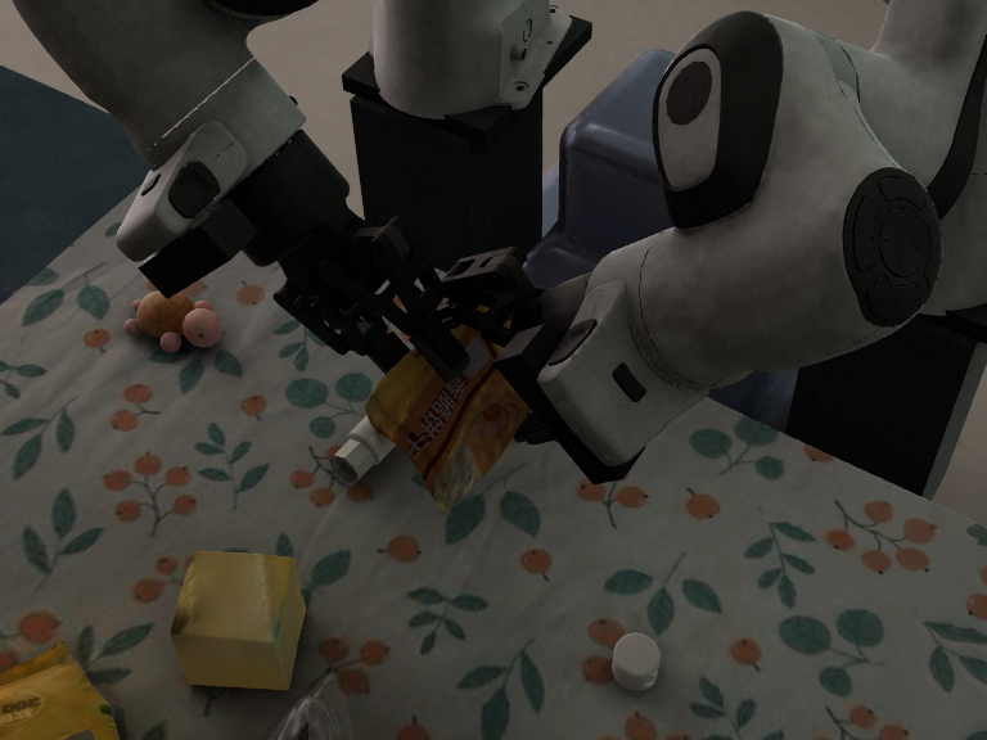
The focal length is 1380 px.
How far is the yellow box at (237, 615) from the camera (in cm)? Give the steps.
Actual size ~ 9.3 cm
Edge pixels: (233, 687), (242, 552)
Size in pixels = sqrt((242 - 233)**2 + (687 - 552)**2) = 135 px
Distance = focal length * actual size / size in pixels = 1380 * 9.3 / 135 = 95.1 cm
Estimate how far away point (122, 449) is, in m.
1.089
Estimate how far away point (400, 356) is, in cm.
87.8
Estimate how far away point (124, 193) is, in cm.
129.0
